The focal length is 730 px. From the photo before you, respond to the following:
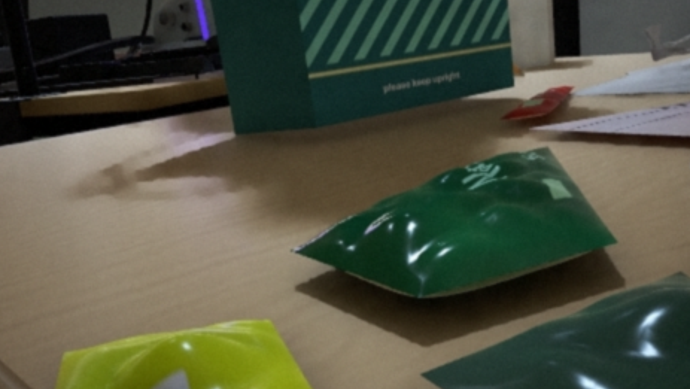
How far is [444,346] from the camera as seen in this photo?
15.8cm

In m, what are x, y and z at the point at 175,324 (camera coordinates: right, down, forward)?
(-0.044, 0.034, 0.189)

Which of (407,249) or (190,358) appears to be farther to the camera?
(407,249)

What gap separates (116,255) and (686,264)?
0.185 metres

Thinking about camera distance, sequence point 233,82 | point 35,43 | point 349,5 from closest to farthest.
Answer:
point 349,5 < point 233,82 < point 35,43

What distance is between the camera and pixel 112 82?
1077 mm

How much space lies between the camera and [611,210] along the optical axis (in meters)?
0.248

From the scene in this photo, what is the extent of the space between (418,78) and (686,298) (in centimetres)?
43.3

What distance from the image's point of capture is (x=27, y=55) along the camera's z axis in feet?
3.420

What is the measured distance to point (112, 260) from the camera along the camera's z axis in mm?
256

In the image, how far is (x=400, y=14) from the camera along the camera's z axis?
52.8 cm

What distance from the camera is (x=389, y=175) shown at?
35.0 cm

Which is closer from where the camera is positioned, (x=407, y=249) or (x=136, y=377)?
(x=136, y=377)

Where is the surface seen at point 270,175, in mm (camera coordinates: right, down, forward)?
(-39, -10, 385)

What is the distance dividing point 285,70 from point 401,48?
0.294 feet

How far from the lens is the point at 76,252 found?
0.271 m

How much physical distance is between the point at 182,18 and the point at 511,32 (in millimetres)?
560
